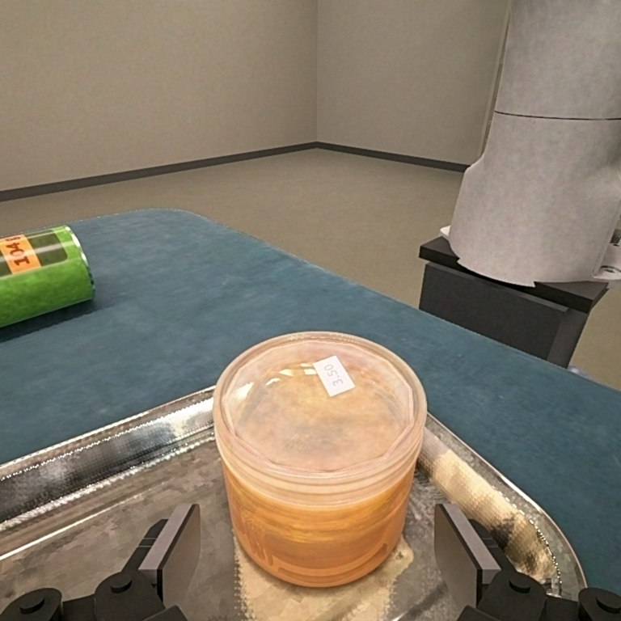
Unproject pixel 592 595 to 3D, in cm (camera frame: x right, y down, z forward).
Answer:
(6.9, 7.0, 10.0)

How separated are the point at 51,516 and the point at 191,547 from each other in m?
0.098

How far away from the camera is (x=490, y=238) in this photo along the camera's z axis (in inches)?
15.27

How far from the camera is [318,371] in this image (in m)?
0.176

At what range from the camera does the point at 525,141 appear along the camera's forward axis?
0.343 meters

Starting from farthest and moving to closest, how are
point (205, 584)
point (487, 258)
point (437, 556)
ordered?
point (487, 258) > point (205, 584) > point (437, 556)

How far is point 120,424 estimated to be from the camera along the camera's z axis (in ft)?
0.714

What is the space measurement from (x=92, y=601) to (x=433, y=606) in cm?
12.3

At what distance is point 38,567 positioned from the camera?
0.170 m

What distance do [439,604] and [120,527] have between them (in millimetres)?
139

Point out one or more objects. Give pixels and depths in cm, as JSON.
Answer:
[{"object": "jar", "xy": [306, 559], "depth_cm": 15.0}]

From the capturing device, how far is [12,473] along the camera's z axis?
0.191 m

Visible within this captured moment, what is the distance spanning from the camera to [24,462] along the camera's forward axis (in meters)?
0.197

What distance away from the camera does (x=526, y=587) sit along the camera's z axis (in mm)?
100

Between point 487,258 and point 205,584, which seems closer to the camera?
point 205,584

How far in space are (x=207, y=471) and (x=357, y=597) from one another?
0.093 m

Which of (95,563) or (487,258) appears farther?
(487,258)

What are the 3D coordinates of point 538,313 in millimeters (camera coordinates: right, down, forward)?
(209, 3, 372)
